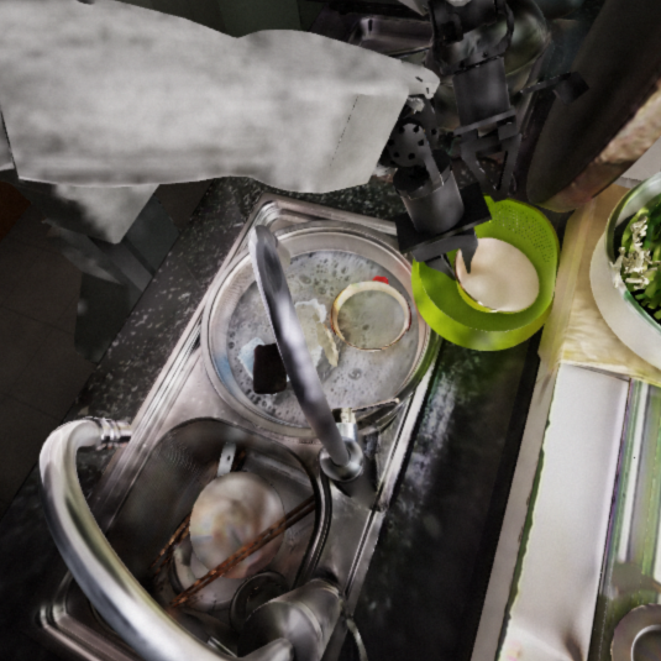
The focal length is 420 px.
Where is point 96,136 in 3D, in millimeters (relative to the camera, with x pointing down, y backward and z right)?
(-109, -235, -132)

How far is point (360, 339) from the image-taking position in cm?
64.6

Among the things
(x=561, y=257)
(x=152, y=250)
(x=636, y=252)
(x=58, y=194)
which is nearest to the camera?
(x=636, y=252)

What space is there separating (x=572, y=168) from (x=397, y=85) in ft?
0.88

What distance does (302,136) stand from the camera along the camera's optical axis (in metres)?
0.31

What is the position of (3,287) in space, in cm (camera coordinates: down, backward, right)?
(-18.2, -176.0, -140.2)

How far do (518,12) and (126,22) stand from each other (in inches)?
26.84

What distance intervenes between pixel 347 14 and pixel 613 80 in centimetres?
68.8

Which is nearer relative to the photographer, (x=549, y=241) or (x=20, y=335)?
(x=549, y=241)

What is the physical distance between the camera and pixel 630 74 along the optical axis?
1.420ft

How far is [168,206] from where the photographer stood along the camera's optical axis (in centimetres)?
185.2

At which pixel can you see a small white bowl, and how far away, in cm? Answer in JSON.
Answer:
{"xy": [498, 282], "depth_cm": 60.3}

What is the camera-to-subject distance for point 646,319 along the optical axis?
0.36 m

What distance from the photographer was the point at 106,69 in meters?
0.23

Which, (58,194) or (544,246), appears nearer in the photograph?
(544,246)

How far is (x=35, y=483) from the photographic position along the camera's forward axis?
0.56 meters

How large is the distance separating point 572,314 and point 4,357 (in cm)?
192.8

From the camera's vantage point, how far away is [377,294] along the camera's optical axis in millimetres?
676
